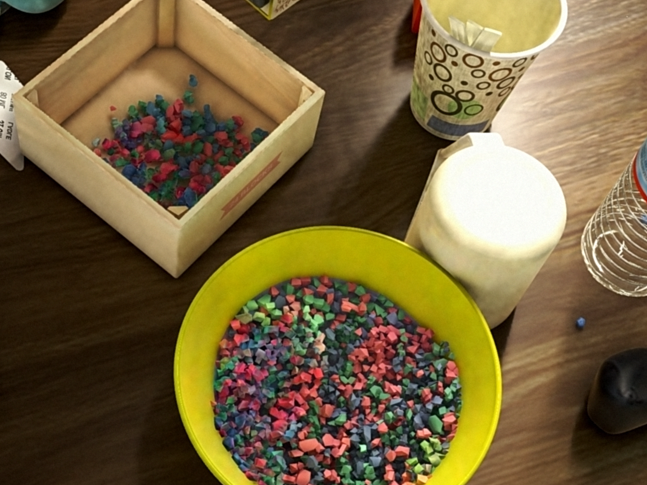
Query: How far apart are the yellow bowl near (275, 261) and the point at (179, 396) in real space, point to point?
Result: 10.3 centimetres
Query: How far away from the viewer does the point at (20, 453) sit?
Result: 64.2 centimetres
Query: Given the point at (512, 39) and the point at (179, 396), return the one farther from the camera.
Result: the point at (512, 39)
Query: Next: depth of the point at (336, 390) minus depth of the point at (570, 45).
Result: -17.0 centimetres
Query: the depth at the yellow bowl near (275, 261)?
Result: 66.0 centimetres
